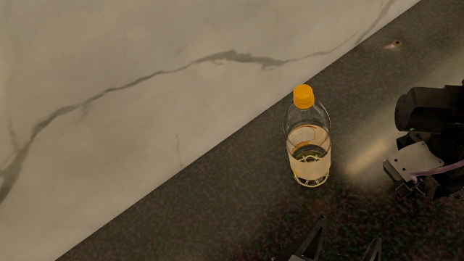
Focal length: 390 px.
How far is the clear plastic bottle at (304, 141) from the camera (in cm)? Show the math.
Actual size ~ 7.9 cm
Edge pixels: (286, 145), (330, 137)
Apparent size = sqrt((330 - 286)**2 + (145 - 137)**2) = 45 px
Depth = focal length * actual size / apparent size = 390 * 7.9 / 45 = 68.5 cm
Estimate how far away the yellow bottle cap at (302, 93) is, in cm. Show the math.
Actual size ~ 2.8 cm
Edge pixels: (293, 93), (312, 93)
Apparent size = 312 - 293 = 19 px
Depth = focal length * actual size / apparent size = 390 * 2.8 / 19 = 57.5 cm
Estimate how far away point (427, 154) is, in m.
0.641
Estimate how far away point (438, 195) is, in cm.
66.4
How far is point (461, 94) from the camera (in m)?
0.561
